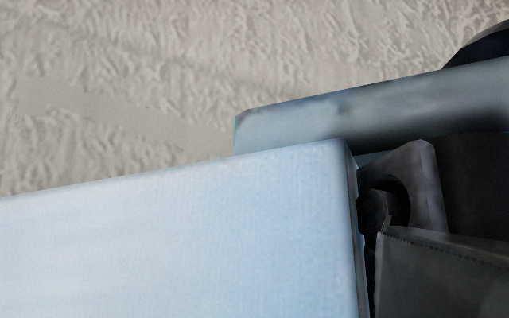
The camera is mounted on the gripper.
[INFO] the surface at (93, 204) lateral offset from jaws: 23 mm left
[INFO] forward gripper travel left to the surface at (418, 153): 17 mm
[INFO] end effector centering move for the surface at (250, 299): 10 mm right and 10 mm down
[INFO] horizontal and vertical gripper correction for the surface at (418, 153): 38 mm right and 13 mm up
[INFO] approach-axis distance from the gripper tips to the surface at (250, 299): 9 mm
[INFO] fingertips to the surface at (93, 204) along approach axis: 33 mm
